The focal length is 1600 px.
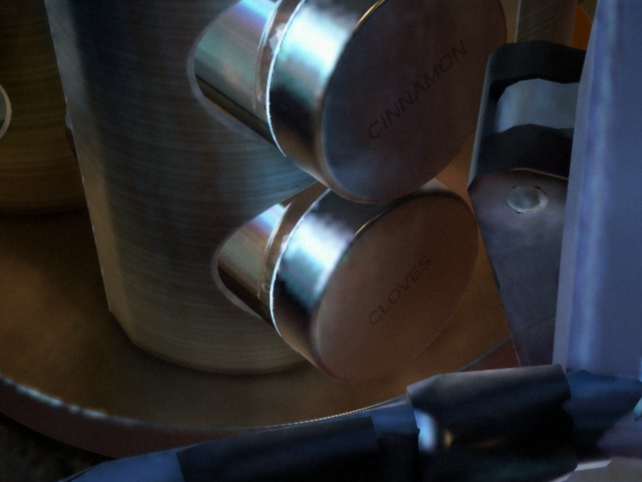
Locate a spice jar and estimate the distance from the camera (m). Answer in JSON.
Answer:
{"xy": [343, 304], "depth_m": 0.307}

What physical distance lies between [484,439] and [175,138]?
0.659ft

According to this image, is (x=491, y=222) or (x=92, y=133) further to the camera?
(x=92, y=133)

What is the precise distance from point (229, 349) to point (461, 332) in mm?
54

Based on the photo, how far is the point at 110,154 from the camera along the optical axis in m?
0.31

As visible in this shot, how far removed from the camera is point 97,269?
37.7cm

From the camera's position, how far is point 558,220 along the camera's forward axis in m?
0.23

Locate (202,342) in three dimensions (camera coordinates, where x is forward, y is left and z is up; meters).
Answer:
(0.349, 0.026, -0.022)

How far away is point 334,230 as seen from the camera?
11.91 inches

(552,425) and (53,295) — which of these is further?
(53,295)

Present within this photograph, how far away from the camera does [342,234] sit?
30.1cm

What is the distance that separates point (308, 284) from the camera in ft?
0.99

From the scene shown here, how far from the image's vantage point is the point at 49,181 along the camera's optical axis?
14.96 inches

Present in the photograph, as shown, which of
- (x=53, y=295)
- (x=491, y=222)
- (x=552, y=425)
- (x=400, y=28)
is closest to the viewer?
(x=552, y=425)

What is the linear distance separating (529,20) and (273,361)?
0.09 meters

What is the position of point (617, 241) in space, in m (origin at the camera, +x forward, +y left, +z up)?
(0.111, -0.021, 0.000)

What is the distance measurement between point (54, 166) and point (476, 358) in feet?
0.35

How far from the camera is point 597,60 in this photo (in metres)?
0.12
